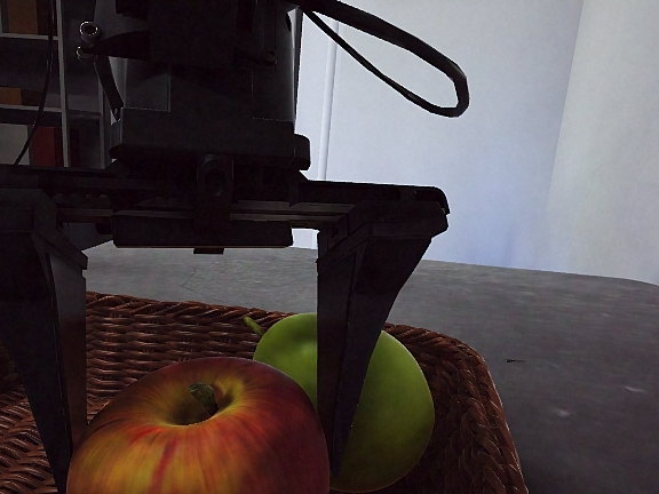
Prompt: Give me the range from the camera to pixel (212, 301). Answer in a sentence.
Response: In camera coordinates, pixel (212, 301) has a depth of 488 millimeters.

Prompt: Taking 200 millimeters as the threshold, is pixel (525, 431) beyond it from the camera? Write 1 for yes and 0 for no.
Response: 1

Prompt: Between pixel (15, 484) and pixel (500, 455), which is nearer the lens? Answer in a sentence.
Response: When pixel (500, 455) and pixel (15, 484) are compared by distance to the camera, the closer is pixel (500, 455).

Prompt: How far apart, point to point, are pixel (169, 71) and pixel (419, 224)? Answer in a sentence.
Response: The direct distance between pixel (169, 71) and pixel (419, 224) works out to 85 millimeters.

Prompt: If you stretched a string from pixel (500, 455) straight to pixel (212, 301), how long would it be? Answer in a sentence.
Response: The distance of pixel (500, 455) from pixel (212, 301) is about 368 millimeters.

